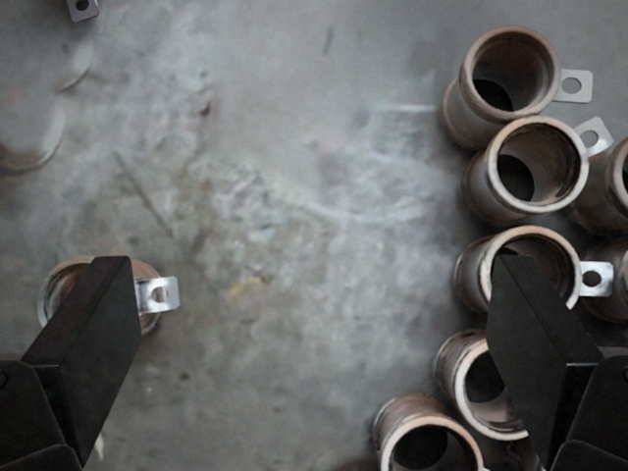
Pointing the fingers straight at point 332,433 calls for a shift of 0.013 m right and 0.238 m down.
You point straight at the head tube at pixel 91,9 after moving 0.160 m left and 0.028 m up.
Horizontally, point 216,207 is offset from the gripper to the left.
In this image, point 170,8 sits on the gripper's left.
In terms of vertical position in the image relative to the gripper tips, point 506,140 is further up.
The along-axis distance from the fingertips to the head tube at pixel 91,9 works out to 0.340 m.
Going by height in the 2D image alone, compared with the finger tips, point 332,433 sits lower.
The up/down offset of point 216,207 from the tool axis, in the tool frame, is 0.102 m down.
